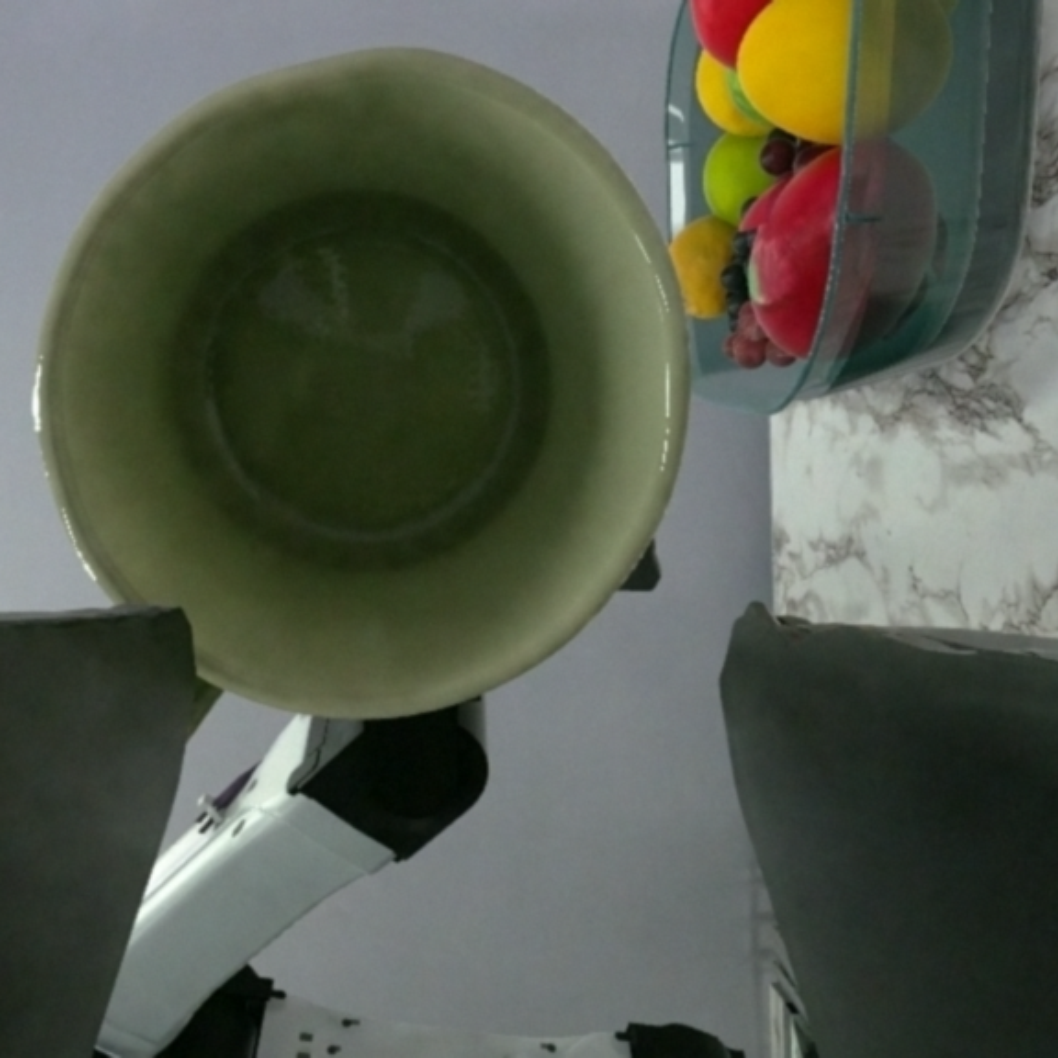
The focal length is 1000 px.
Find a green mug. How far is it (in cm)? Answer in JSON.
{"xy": [428, 300], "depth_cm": 20.2}
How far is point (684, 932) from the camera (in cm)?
83.2
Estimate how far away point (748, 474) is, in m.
0.83
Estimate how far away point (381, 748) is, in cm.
36.0
